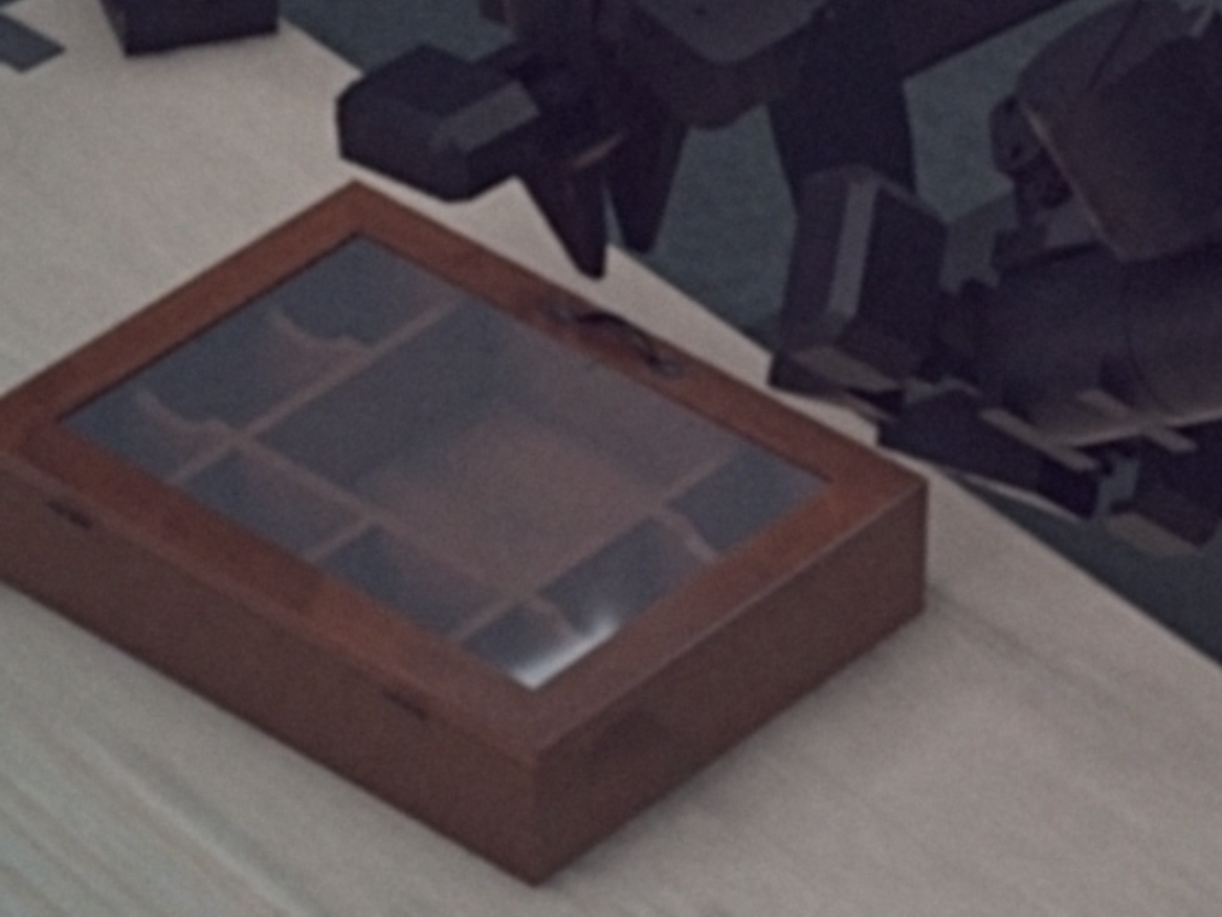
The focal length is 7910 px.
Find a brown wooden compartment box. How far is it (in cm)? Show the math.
Pixel: (348, 572)
Endpoints: (110, 328), (782, 712)
Apparent span = √((782 − 110)² + (712 − 328)²) = 774 px
Actual span ≈ 27.2 cm
Depth = focal length × actual span ÷ apparent span = 7910 × 27.2 ÷ 774 = 278.0 cm
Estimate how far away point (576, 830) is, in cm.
253.3
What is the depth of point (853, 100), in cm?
305.4
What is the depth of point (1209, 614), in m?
2.908
